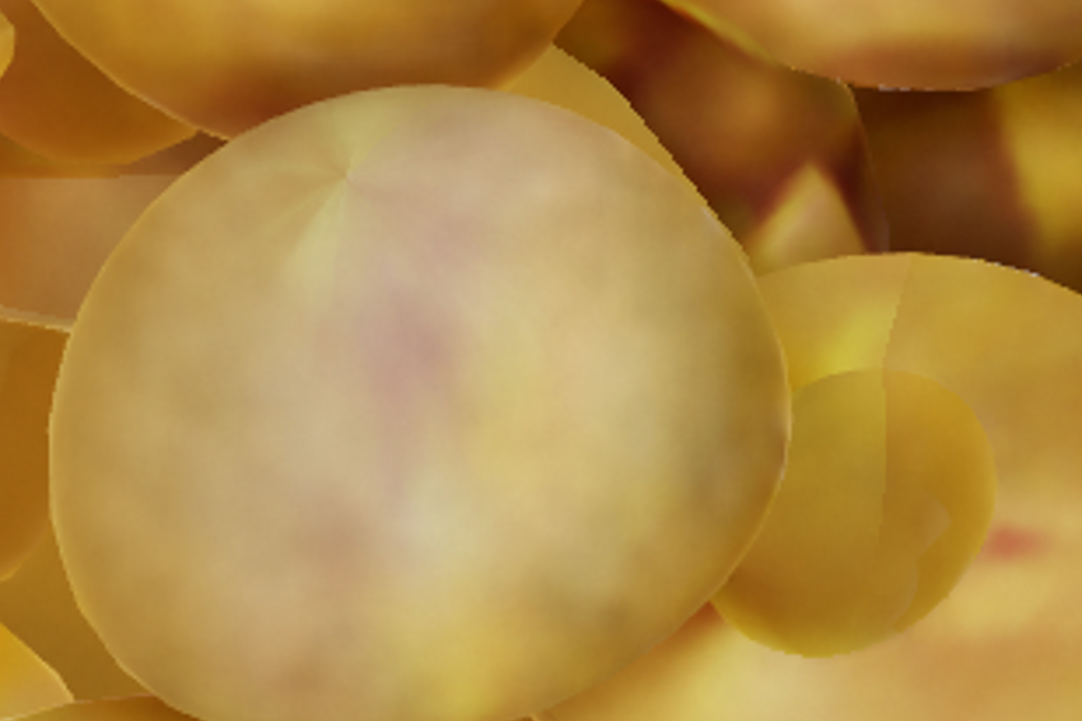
(1) From this photo, how wide is the yellow fruit?
A. 22.3 cm
B. 11.4 cm
C. 5.9 cm
D. 3.0 cm
Solution: C. 5.9 cm
(2) From the camera, how far is the yellow fruit?
A. 14.8 cm
B. 6.7 cm
Solution: A. 14.8 cm
